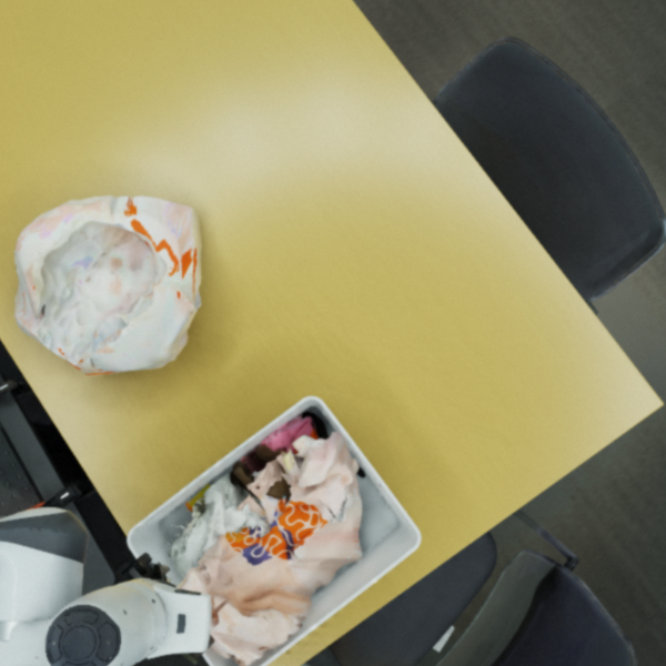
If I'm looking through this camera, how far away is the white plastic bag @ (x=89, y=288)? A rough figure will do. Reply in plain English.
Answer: I'd estimate 1.3 metres.
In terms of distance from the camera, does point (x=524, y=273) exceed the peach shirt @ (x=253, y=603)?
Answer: yep
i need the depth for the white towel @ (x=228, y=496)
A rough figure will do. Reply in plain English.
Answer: Close to 1.2 metres.
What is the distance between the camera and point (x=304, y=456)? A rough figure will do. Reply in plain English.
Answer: The depth is 1.2 metres.
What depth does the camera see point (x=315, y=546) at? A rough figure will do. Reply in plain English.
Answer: Roughly 1.2 metres.
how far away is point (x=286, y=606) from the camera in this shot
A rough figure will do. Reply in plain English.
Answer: It's roughly 1.2 metres from the lens.
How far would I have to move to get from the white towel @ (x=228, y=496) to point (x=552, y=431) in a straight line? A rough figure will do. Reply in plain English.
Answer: It's about 0.6 metres.
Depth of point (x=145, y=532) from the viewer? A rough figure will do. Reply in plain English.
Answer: 1.2 metres or so.
